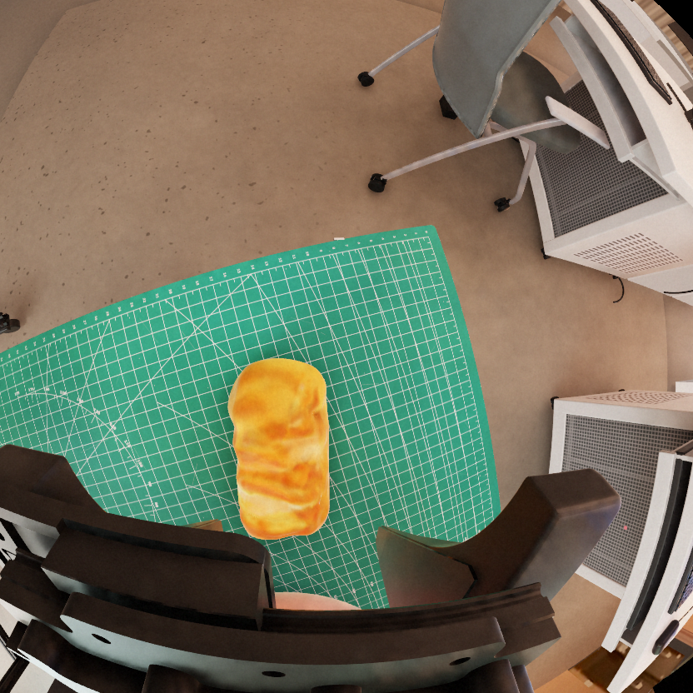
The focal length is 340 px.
(1) I'm trying to tell which is farther from the camera, the point at (x=421, y=99) or the chair at (x=497, y=76).
[a] the point at (x=421, y=99)
[b] the chair at (x=497, y=76)
Solution: a
(2) I'm trying to tell which is farther from the camera, the point at (x=421, y=478) or the point at (x=445, y=194).
[a] the point at (x=421, y=478)
[b] the point at (x=445, y=194)
Solution: b
(3) I'm trying to tell which is farther from the camera, the point at (x=167, y=506) or the point at (x=181, y=138).
[a] the point at (x=167, y=506)
[b] the point at (x=181, y=138)
Solution: b
(4) I'm trying to tell which is farther from the camera, the point at (x=404, y=211) or the point at (x=220, y=270).
[a] the point at (x=404, y=211)
[b] the point at (x=220, y=270)
Solution: a
(5) Measure how far the point at (x=404, y=211) and the point at (x=445, y=194) are from each other.
[a] 31.8 cm
[b] 20.0 cm
Solution: b
